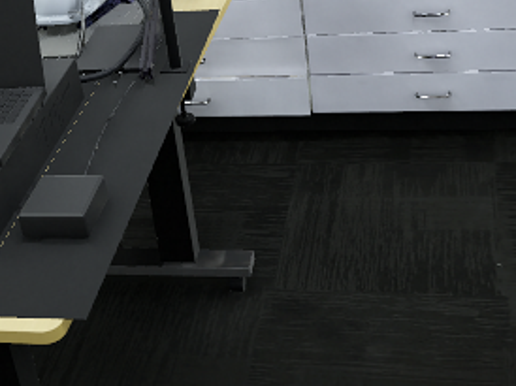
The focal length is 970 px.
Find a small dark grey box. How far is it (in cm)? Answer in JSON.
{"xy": [57, 202], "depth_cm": 148.4}
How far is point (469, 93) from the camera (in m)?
3.040
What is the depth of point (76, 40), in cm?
210.8
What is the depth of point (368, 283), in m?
2.626
